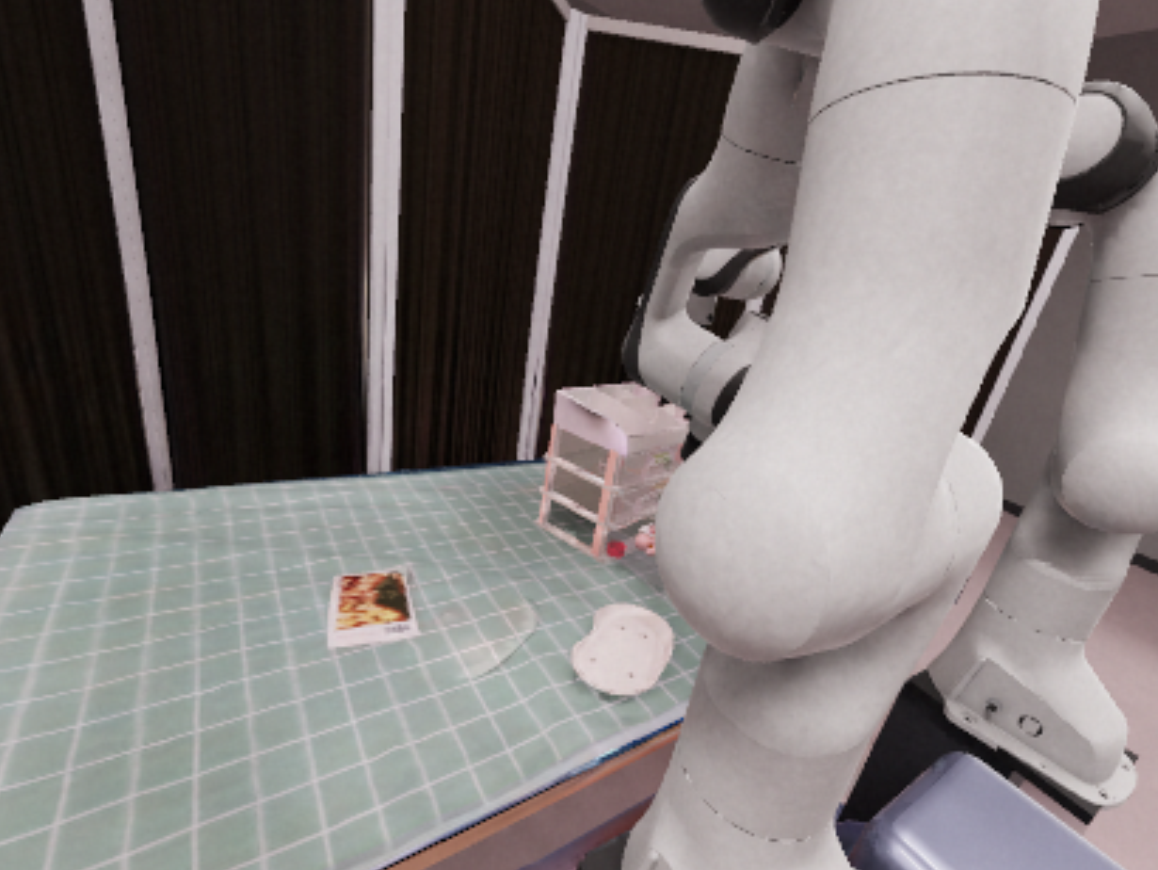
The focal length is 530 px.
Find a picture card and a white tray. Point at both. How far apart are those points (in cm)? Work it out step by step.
Picture card: pixel (360, 594), depth ~ 66.7 cm
White tray: pixel (617, 662), depth ~ 63.9 cm
Gap across the image ~ 33.3 cm
Depth gap = 66.7 - 63.9 = 2.8 cm
Straight-line distance = sqrt(gap across the image**2 + depth gap**2) = sqrt(33.3**2 + 2.8**2) = 33.4 cm
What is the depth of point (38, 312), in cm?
83.8
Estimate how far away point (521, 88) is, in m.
1.21
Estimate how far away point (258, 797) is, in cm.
42.4
